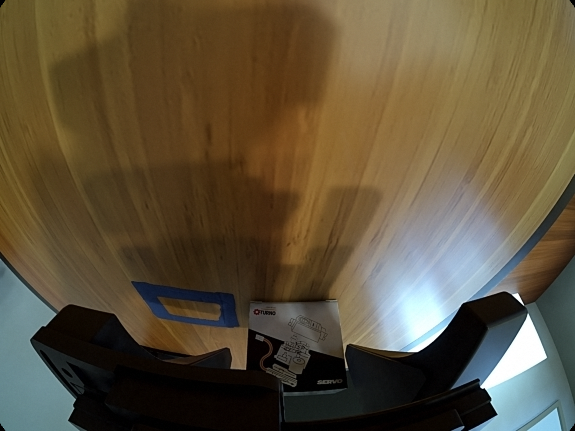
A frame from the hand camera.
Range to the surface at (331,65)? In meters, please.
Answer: 0.062 meters
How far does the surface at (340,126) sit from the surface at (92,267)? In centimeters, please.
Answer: 18.2 centimeters
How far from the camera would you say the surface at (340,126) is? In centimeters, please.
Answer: 7.6 centimeters
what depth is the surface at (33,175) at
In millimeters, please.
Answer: 79 millimeters
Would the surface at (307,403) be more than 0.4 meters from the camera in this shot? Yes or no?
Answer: yes
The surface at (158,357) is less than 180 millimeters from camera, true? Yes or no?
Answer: no
